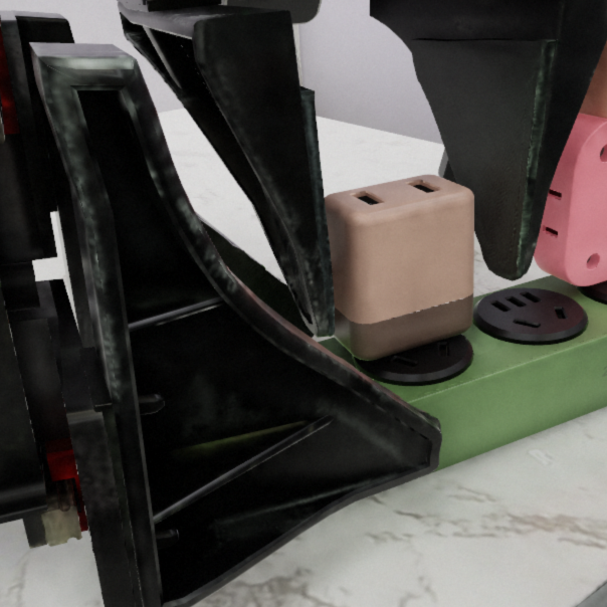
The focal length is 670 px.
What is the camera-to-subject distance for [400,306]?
19.2 cm

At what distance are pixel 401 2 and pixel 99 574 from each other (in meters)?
0.203

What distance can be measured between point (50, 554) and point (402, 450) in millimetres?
102

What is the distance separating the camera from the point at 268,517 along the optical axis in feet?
0.485

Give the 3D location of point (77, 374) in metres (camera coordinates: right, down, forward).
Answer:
(-0.038, 0.012, 0.115)

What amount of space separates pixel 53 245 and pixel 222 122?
0.066 meters

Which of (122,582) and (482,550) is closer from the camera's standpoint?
(122,582)

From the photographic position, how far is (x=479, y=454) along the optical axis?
0.203 meters

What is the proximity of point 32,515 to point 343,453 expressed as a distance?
2.65 inches

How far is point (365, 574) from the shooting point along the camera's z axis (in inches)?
6.57

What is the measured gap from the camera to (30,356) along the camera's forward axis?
0.136 meters

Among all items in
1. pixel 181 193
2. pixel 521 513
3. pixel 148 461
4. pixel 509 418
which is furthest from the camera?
pixel 509 418

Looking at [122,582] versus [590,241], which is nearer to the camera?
[122,582]

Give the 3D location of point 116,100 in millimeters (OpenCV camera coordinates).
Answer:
(-26, -28, 99)

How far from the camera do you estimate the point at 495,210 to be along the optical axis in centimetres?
20.2

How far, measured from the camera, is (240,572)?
0.135 m

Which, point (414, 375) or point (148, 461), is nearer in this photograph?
point (148, 461)

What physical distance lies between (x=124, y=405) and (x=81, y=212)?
0.100 feet

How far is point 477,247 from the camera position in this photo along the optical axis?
35.4 centimetres

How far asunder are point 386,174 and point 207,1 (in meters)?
0.315

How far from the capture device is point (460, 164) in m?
0.214

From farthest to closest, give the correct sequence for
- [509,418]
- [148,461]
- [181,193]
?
[509,418], [148,461], [181,193]

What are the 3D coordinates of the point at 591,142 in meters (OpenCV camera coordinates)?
(0.087, -0.048, 0.203)
